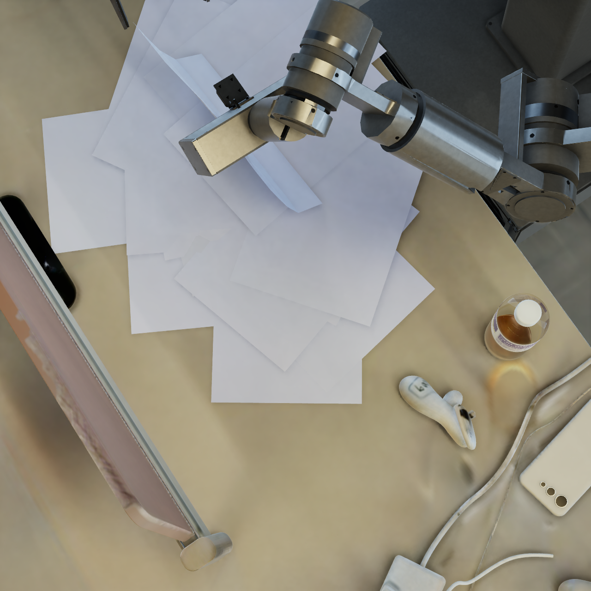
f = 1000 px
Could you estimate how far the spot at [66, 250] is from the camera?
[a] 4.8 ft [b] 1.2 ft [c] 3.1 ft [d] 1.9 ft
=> a
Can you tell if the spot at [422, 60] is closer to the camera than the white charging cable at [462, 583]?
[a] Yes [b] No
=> b
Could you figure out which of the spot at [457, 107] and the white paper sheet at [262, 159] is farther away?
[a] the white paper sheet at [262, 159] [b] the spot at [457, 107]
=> b
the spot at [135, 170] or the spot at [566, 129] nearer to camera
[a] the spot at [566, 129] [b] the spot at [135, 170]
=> a
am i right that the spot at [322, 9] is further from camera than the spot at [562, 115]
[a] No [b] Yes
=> a
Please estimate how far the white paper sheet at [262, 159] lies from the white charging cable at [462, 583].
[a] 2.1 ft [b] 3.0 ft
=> a
